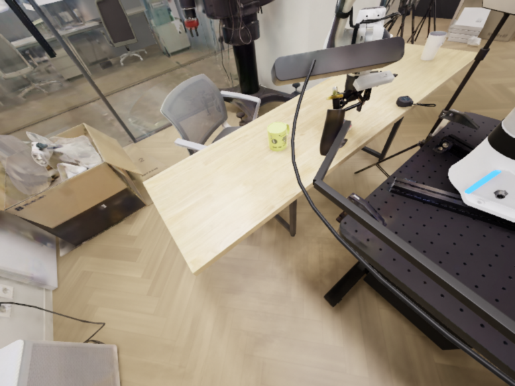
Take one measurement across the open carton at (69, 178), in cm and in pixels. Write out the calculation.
Physical span ~ 93.9 cm
Endpoints: (62, 132), (79, 244)
Span in pixels = sqrt((79 - 62)**2 + (244 - 132)**2) = 113 px
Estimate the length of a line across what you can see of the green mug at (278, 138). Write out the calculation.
Physical span ~ 12.3 cm
Endpoints: (278, 121), (278, 151)
Span in pixels = 151 - 121 = 30 px
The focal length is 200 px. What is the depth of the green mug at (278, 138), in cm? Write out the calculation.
Distance = focal length * physical span / span in pixels = 200 * 12.3 / 30 = 82.0 cm
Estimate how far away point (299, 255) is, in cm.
127.5
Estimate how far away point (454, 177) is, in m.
0.472
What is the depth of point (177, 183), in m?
0.856
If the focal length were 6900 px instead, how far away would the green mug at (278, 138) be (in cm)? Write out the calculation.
Distance = focal length * physical span / span in pixels = 6900 * 12.3 / 30 = 2829.0 cm
